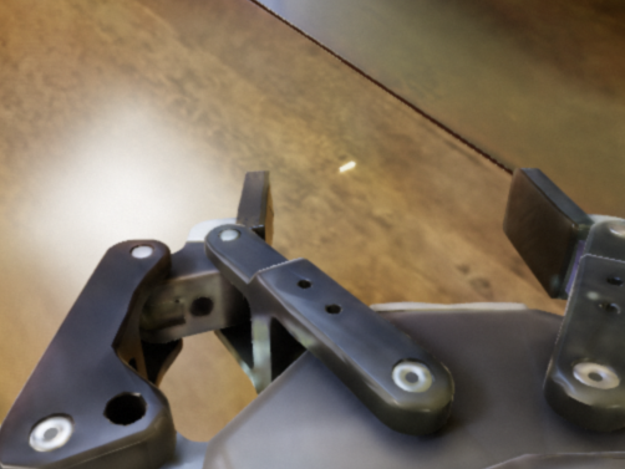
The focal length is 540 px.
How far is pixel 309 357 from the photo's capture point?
90 mm

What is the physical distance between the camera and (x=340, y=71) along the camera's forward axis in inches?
11.23

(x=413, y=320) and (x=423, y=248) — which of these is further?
(x=423, y=248)

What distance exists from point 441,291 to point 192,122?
6.25 inches

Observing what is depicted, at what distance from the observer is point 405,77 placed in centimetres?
28.0

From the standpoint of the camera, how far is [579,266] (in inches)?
4.07

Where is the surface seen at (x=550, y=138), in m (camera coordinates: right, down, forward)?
(0.114, -0.046, 0.264)

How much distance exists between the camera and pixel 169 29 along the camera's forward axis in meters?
0.308

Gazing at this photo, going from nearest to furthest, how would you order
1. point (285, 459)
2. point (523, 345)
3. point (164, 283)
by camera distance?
point (285, 459)
point (523, 345)
point (164, 283)

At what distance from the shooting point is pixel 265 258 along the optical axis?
11.1 centimetres

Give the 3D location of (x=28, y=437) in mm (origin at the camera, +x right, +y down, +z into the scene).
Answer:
(-38, 27, 71)

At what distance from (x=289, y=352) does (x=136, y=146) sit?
0.741ft

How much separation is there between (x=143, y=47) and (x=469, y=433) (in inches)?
11.60

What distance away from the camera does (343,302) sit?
9.1cm

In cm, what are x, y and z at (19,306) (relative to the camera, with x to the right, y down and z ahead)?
(-16.2, 4.0, 29.1)

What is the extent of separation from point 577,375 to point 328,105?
0.225 metres

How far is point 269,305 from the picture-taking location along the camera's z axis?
0.318ft

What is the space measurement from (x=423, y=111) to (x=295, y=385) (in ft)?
0.709

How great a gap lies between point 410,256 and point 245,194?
0.443 ft

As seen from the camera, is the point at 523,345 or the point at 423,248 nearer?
the point at 523,345

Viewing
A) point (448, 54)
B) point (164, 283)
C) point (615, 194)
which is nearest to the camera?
point (164, 283)

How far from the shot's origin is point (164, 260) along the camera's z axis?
0.112 metres

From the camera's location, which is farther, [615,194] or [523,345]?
[615,194]
